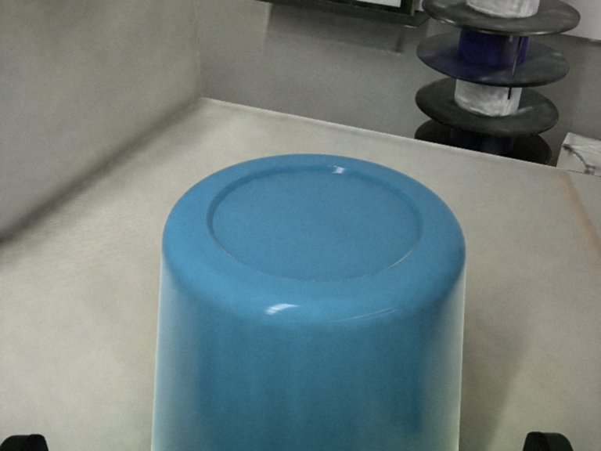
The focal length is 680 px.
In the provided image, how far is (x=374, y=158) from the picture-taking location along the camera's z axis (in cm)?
33.1

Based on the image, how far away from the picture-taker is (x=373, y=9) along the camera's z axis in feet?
3.766

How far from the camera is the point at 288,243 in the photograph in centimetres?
12.1

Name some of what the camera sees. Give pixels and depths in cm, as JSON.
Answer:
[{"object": "spool", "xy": [494, 113], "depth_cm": 97.2}]

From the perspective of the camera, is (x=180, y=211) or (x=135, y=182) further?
(x=135, y=182)

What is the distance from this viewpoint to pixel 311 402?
112 millimetres

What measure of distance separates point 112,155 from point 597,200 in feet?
0.730

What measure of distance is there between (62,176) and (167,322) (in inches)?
7.40

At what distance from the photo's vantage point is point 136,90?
327 millimetres

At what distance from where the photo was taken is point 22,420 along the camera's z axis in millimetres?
193

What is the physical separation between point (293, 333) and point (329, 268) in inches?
0.58

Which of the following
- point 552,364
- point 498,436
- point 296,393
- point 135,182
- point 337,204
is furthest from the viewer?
point 135,182

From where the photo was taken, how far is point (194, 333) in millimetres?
115

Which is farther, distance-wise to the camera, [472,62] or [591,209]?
[472,62]

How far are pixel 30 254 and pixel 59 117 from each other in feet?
0.195

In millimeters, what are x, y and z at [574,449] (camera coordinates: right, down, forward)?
(76, 62, 189)

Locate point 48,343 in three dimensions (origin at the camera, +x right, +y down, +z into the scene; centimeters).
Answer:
(-8.1, 3.8, 21.9)

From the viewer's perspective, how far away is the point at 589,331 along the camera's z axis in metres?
0.230
